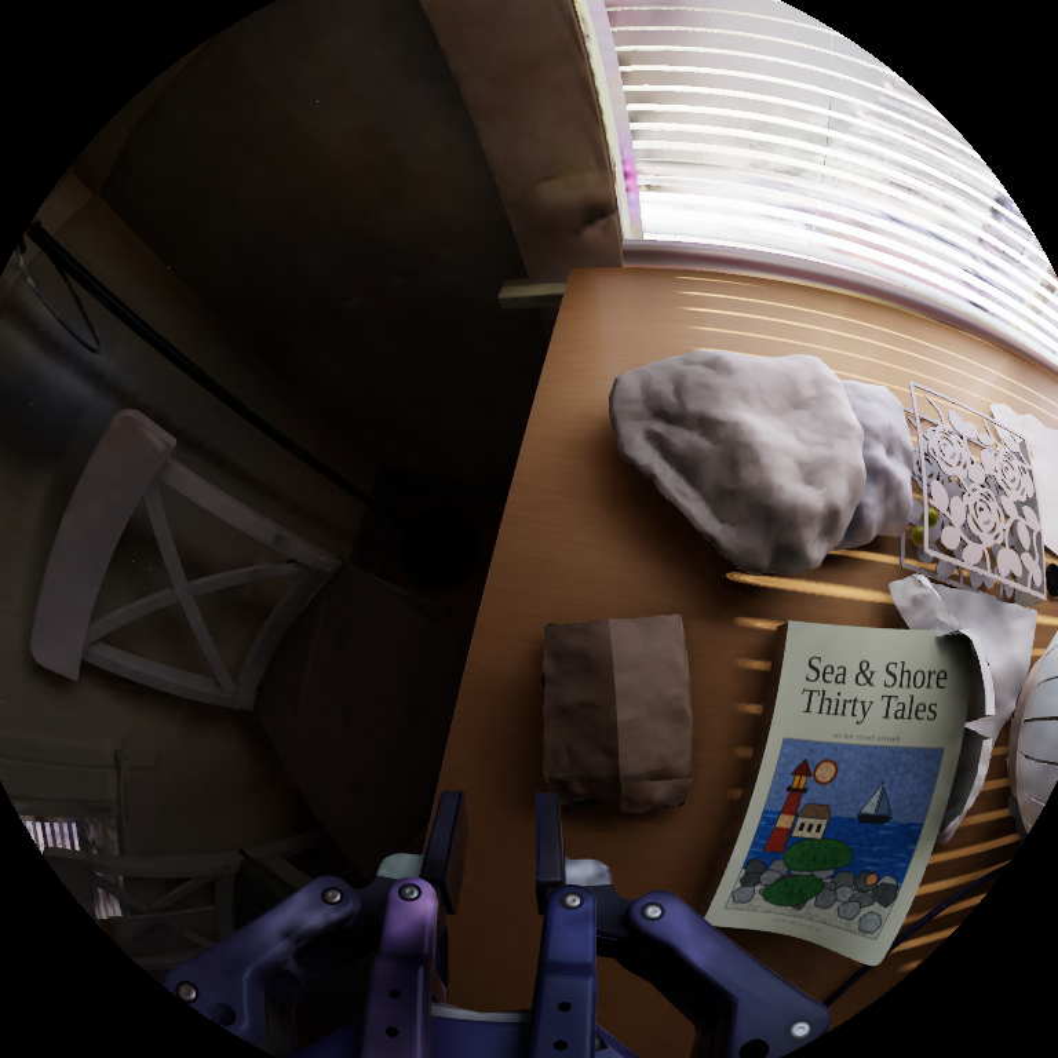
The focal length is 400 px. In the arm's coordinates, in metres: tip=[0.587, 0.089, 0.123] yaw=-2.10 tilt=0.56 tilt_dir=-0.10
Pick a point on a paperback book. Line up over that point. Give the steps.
Paperback book: at (824, 850)
Going straight down, the gripper lands at: (556, 758)
Offset right in the picture ≈ 0.156 m
Offset up in the picture ≈ -0.075 m
Picture right, in the arm's axes = (cos(yaw), sin(yaw)) = (cos(-2.10), sin(-2.10)) = (-0.505, -0.863)
Picture up, in the arm's axes = (-sin(yaw), cos(yaw)) = (0.863, -0.505)
Move = offset right * picture right + offset up * picture up = 0.156 * (-0.505, -0.863) + (-0.075) * (0.863, -0.505) = (-0.144, -0.097) m
Target = tip + move = (0.587, 0.089) + (-0.144, -0.097) = (0.443, -0.008) m
Length of the move = sqrt((-0.144)^2 + (-0.097)^2) = 0.174 m
Already lined up (within 0.02 m)? 0.174 >= 0.02, so no
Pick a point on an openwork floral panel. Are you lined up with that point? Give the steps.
Openwork floral panel: at (942, 568)
Going straight down, the gripper lands at: (556, 758)
Offset right in the picture ≈ 0.293 m
Offset up in the picture ≈ 0.086 m
Picture right, in the arm's axes = (cos(yaw), sin(yaw)) = (cos(-2.10), sin(-2.10)) = (-0.505, -0.863)
Picture up, in the arm's axes = (-sin(yaw), cos(yaw)) = (0.863, -0.505)
Move = offset right * picture right + offset up * picture up = 0.293 * (-0.505, -0.863) + 0.086 * (0.863, -0.505) = (-0.074, -0.296) m
Target = tip + move = (0.587, 0.089) + (-0.074, -0.296) = (0.513, -0.207) m
Length of the move = sqrt((-0.074)^2 + (-0.296)^2) = 0.305 m
Lined up (within 0.02 m)? 0.305 >= 0.02, so no
